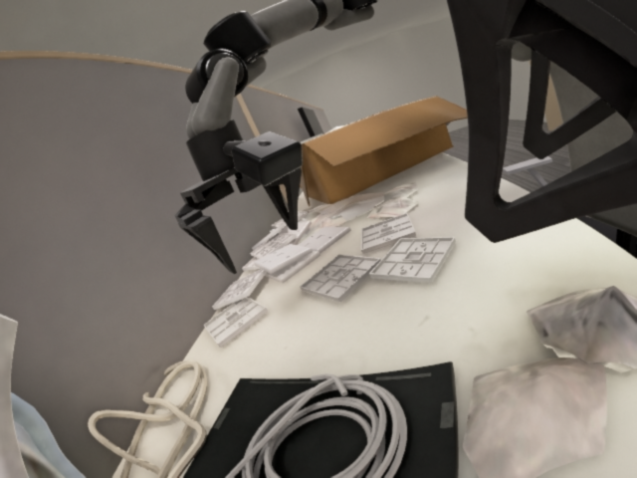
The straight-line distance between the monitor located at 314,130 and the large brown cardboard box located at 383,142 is one thousand five millimetres.
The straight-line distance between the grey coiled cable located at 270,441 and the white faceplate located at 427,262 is two hundred sixty millimetres.
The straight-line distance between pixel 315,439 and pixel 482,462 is one hundred twelve millimetres.
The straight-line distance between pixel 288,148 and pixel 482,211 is one hundred fifty-four millimetres.
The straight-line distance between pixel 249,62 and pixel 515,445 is three hundred ninety millimetres.
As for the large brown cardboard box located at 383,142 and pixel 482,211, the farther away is the large brown cardboard box located at 383,142.
